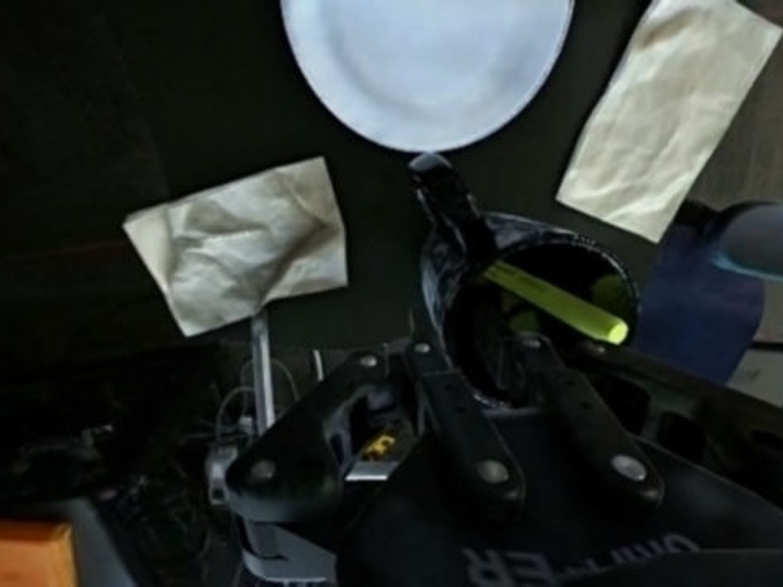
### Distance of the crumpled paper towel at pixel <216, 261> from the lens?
Somewhere near 29.5 cm.

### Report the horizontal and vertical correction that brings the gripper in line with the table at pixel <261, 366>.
Needs 12.1 cm left and 8.1 cm down to point at the table at pixel <261, 366>.

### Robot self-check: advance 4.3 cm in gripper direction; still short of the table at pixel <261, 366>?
yes

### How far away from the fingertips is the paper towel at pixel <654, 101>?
Close to 25.9 cm.

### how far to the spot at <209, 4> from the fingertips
Something like 26.6 cm.

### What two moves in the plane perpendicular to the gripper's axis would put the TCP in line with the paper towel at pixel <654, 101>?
The alignment correction needed for the paper towel at pixel <654, 101> in the end effector's frame is 18.1 cm right and 10.9 cm up.

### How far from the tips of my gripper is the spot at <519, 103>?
Around 19.0 cm, I'd say.

